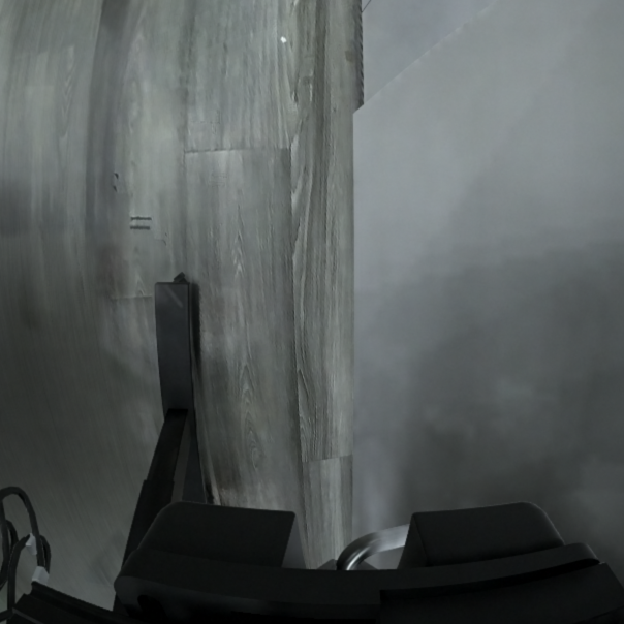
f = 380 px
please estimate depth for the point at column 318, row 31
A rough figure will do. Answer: ~71 centimetres
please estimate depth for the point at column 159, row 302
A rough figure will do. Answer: ~71 centimetres
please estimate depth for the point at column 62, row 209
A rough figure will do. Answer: ~70 centimetres
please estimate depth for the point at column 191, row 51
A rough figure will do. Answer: ~68 centimetres
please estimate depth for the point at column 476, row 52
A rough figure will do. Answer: ~7 centimetres
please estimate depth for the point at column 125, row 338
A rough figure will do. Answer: ~79 centimetres
